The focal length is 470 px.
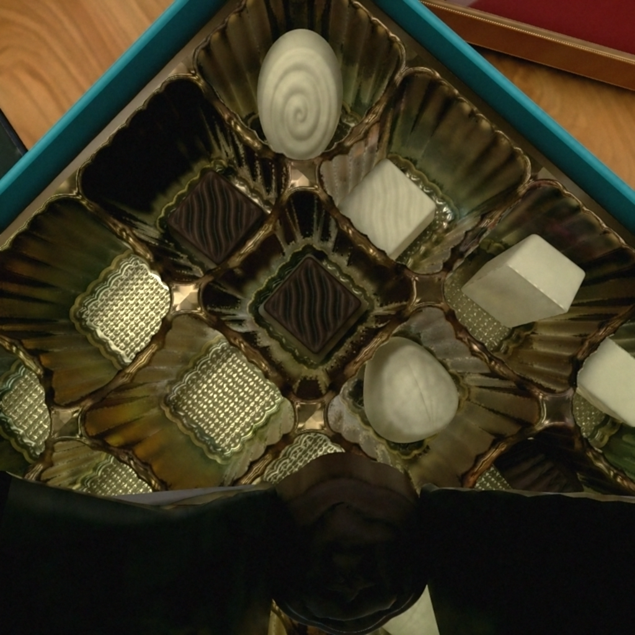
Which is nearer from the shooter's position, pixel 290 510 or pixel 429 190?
pixel 290 510

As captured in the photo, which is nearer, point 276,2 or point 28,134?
point 276,2

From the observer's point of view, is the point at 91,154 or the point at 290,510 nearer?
the point at 290,510

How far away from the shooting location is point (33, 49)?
17.7cm

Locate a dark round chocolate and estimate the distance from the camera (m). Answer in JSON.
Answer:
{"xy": [379, 555], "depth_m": 0.069}

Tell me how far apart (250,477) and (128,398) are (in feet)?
0.138

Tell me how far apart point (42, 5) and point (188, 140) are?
9.5cm

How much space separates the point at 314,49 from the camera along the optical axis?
0.134 metres

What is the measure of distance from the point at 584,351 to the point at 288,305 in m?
0.085

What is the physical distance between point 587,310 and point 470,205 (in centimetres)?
4.7

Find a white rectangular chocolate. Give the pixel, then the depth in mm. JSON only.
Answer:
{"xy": [526, 297], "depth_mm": 140}

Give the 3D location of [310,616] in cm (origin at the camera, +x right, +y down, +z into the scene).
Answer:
(-0.1, 4.5, 7.2)

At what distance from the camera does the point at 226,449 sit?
162 millimetres

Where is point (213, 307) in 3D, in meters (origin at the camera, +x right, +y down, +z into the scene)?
(-0.027, -0.003, 0.125)

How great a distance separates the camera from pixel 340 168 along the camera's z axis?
0.136 m

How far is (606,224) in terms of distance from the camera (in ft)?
0.388

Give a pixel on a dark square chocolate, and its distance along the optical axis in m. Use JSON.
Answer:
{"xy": [309, 312], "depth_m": 0.149}

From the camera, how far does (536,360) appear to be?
0.141 m

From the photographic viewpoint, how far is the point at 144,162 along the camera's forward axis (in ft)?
0.450

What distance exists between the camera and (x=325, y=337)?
149mm

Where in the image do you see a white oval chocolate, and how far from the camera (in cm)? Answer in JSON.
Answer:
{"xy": [288, 84], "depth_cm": 13.8}
